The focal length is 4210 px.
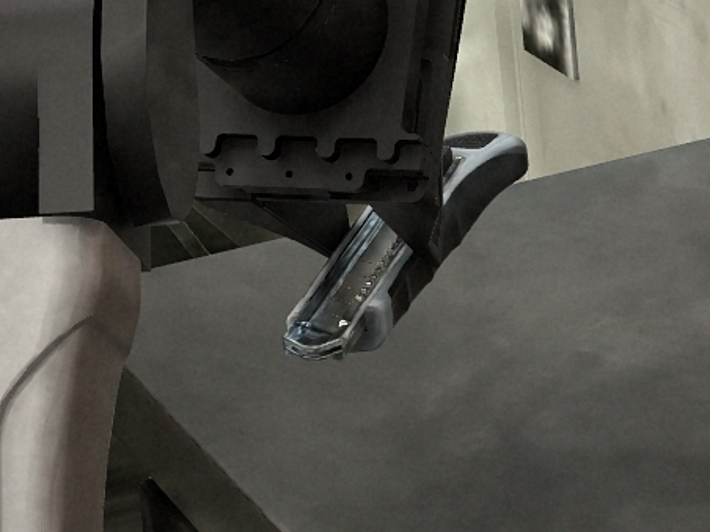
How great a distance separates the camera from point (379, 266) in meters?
1.376

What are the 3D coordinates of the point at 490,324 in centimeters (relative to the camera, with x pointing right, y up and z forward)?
(4.9, -2.1, 151.7)

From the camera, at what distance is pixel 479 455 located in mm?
1409

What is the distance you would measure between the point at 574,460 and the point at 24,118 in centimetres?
51.8

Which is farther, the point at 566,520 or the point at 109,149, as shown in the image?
the point at 566,520

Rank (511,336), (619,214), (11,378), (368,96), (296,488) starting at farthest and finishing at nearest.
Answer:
(619,214), (511,336), (296,488), (368,96), (11,378)

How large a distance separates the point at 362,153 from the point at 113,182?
39.3 cm

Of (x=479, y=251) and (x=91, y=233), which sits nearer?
(x=91, y=233)

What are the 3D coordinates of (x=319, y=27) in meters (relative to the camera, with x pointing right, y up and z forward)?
(-0.011, 0.072, 1.269)

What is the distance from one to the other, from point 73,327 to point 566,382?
57.5cm

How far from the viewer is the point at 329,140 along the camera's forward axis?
131.0 cm

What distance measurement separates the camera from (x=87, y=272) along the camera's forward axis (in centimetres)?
90.3

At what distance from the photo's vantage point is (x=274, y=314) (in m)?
1.547

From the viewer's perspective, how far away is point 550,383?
1.460 meters

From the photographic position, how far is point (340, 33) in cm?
128.2

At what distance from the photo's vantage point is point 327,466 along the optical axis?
141.3 centimetres

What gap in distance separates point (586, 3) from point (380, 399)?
165.9cm

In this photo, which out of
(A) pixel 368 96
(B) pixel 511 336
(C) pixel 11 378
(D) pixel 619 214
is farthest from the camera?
(D) pixel 619 214

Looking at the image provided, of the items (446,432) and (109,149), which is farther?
(446,432)

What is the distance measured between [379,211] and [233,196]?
4.8 centimetres

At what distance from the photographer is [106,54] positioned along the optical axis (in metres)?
0.906

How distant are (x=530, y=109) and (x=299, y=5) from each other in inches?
78.97

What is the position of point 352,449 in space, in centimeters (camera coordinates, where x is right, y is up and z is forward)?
(-0.1, -6.2, 142.5)
